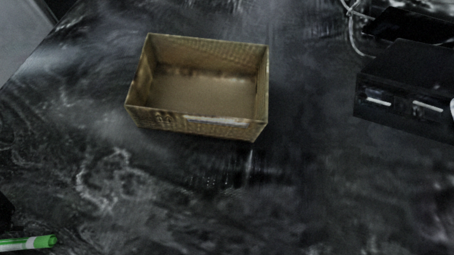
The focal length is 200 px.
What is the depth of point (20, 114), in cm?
41.2
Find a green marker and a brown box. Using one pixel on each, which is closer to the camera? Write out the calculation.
Green marker: at (8, 246), depth: about 30.8 cm
Brown box: at (193, 90), depth: about 42.9 cm
Comparison: 30.8 < 42.9
Answer: green marker
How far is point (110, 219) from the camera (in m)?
0.338
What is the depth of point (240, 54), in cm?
39.8
